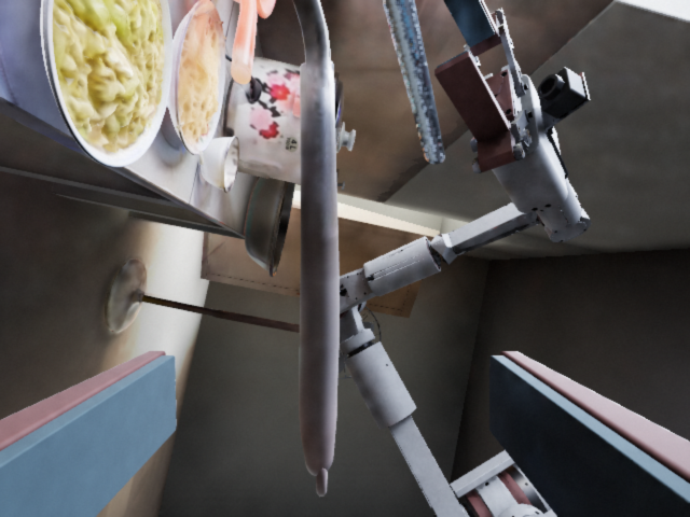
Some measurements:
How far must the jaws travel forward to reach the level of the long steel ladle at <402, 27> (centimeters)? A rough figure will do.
about 13 centimeters
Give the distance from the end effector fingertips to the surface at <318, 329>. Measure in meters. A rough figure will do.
about 0.03 meters
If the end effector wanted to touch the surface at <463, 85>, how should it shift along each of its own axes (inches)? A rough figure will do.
right: 3 inches, up: 5 inches and forward: 5 inches
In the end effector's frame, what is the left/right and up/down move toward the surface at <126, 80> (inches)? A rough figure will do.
left: 7 inches and up: 7 inches
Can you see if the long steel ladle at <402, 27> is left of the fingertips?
no
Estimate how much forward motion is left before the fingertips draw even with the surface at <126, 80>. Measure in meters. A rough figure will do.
about 0.20 meters
